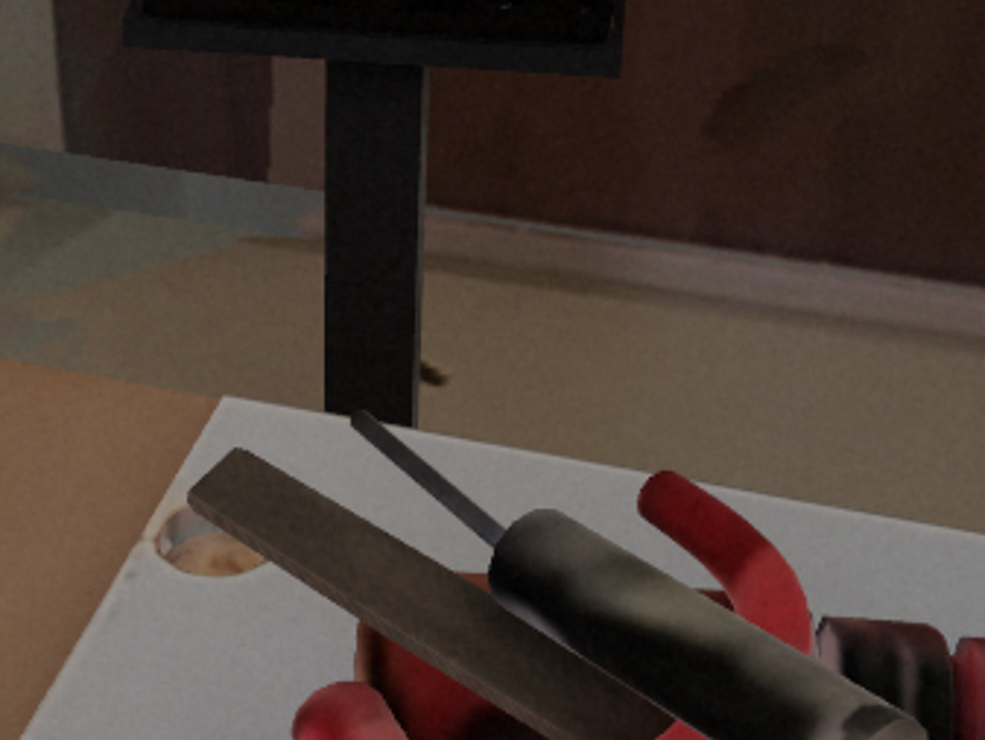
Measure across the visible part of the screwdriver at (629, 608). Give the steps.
Real size ≈ 2.7 cm
Edges: (593, 666), (656, 567)
Size in pixels = √((656 - 593)² + (666 - 567)²) = 117 px
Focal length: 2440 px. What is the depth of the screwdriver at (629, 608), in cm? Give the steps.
Depth = focal length · real size / size in pixels = 2440 · 2.7 / 117 = 56.3 cm
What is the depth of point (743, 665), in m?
0.523
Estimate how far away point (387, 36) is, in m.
1.019
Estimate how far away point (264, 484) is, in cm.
59.9
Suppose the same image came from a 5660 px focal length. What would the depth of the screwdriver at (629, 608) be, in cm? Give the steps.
Depth = focal length · real size / size in pixels = 5660 · 2.7 / 117 = 130.6 cm
